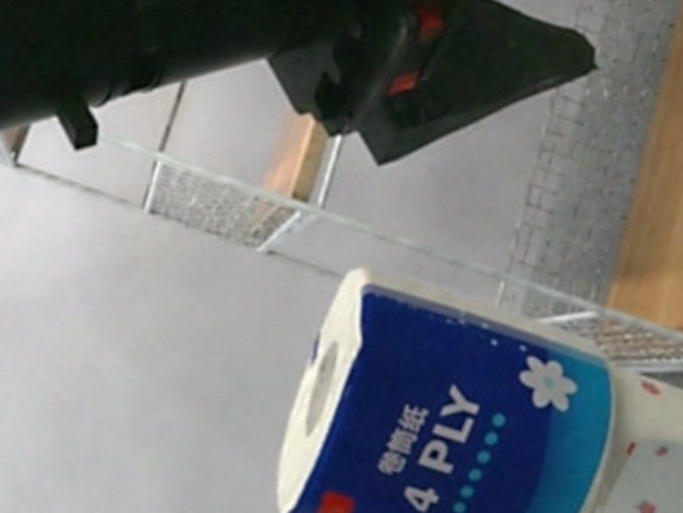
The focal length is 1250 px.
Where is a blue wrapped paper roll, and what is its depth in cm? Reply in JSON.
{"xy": [459, 416], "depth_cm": 47.7}
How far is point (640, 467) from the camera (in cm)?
47.8
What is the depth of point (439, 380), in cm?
47.9
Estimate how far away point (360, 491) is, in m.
0.478
